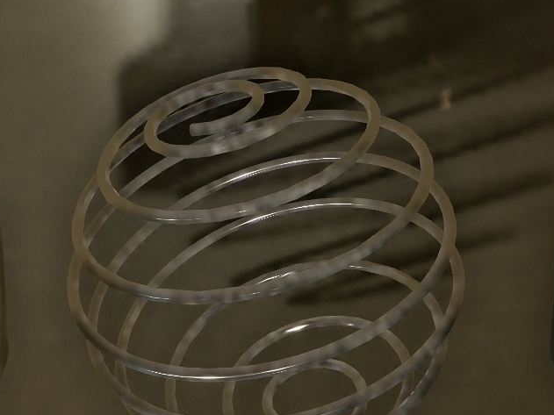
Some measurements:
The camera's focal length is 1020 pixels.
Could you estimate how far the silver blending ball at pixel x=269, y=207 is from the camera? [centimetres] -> Maybe 11.1 centimetres.
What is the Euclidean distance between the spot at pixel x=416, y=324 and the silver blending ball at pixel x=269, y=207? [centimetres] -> Estimated: 6.8 centimetres.
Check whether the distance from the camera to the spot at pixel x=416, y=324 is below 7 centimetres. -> no
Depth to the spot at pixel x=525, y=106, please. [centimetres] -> The depth is 15.9 centimetres.
